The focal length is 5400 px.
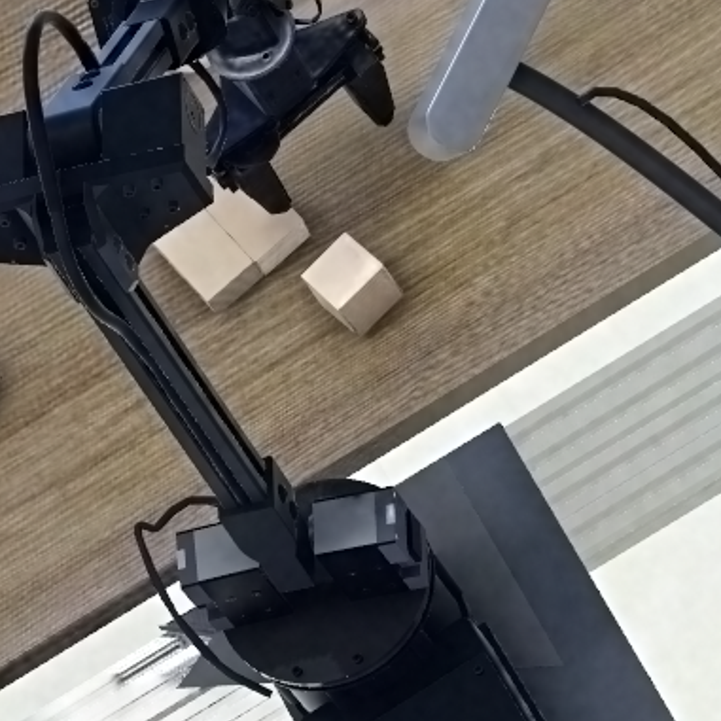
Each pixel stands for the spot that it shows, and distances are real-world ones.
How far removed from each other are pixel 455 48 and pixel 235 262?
0.419 m

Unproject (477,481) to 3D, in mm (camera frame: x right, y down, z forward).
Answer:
(54, 55, 2465)

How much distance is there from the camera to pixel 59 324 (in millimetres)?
2591

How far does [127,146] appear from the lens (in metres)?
2.138

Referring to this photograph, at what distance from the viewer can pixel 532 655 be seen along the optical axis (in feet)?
7.925

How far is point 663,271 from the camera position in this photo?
250.7 cm

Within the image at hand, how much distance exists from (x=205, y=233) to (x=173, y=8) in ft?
0.949

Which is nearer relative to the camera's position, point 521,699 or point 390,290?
point 521,699

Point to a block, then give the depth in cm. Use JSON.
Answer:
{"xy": [354, 299], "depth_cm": 251.1}

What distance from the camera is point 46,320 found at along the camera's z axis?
2.594 meters

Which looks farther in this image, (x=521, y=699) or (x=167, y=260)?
(x=167, y=260)

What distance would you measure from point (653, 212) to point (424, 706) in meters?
0.289

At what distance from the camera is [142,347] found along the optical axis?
2188 mm

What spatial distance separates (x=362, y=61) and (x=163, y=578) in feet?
0.846

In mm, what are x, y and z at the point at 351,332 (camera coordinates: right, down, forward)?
(-4, -13, 2536)

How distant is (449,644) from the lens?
2373 mm

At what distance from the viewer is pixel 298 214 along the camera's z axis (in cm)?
255.7
